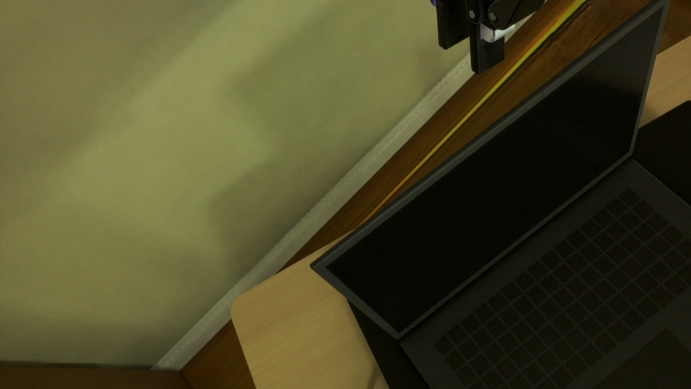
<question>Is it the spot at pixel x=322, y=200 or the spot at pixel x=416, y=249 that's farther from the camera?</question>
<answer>spot at pixel x=322, y=200</answer>
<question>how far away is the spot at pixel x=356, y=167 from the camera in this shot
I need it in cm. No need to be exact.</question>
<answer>161</answer>
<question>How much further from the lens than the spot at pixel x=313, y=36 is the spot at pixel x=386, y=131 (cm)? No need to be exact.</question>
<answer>53</answer>
